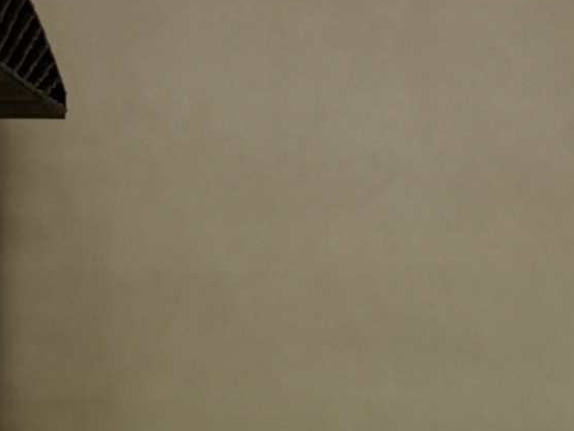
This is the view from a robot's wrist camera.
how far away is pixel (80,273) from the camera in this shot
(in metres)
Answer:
roughly 0.27 m
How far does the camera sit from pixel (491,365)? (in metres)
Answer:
roughly 0.26 m
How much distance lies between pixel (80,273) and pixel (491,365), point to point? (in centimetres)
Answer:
roughly 15 cm
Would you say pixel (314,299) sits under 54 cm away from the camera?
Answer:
yes
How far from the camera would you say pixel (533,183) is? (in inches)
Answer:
roughly 11 in
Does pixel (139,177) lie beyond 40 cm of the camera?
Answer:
no
